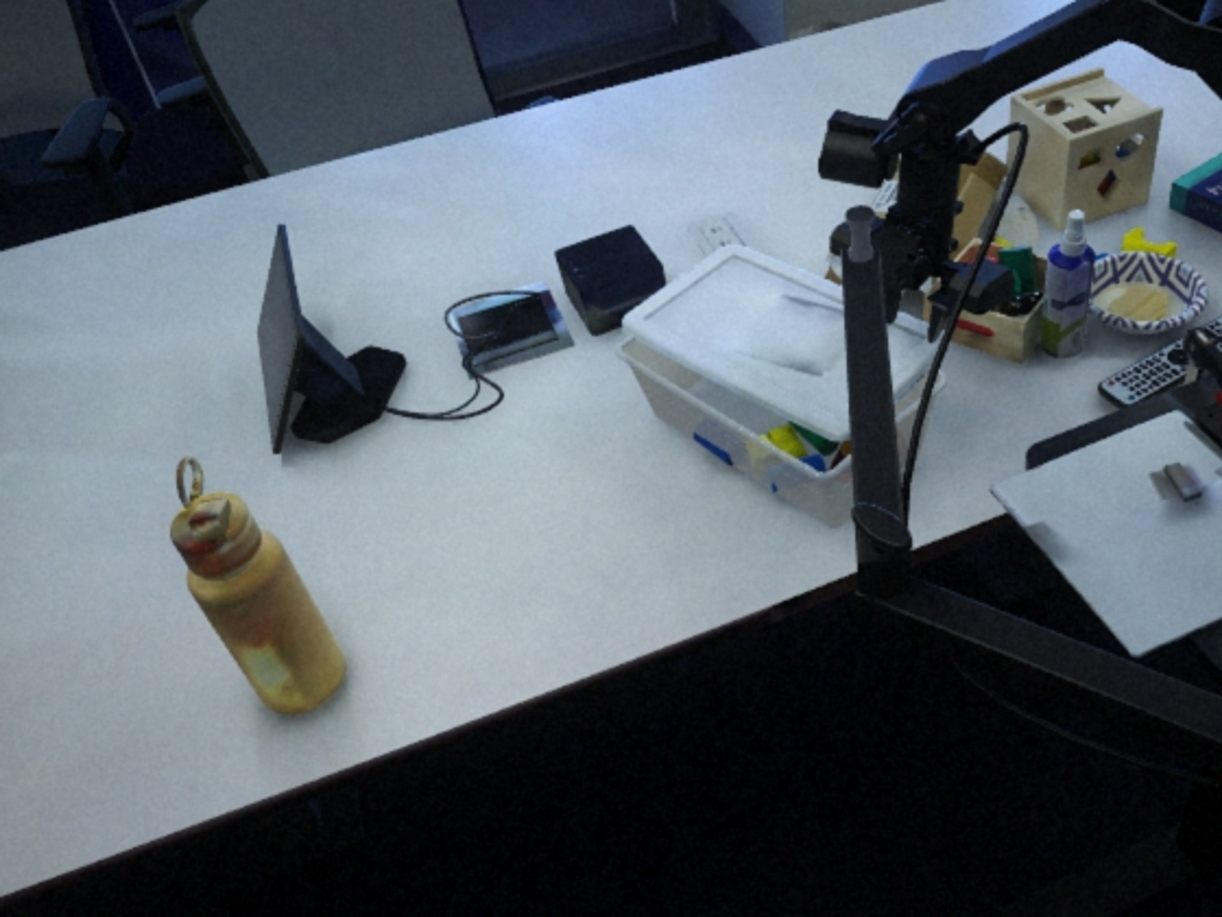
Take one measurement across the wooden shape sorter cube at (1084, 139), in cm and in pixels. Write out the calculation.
Actual size ≈ 19.5 cm
Endpoints: (1064, 79), (1110, 215)
Size in pixels = √((1110 - 1064)² + (215 - 79)²) = 144 px
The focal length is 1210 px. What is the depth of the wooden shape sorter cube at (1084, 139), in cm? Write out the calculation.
Depth = focal length × actual size / size in pixels = 1210 × 19.5 / 144 = 163.9 cm
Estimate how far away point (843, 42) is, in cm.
209.8
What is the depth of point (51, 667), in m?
1.303
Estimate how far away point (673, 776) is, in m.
1.959
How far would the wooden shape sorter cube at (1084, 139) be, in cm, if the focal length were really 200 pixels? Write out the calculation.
Depth = focal length × actual size / size in pixels = 200 × 19.5 / 144 = 27.1 cm
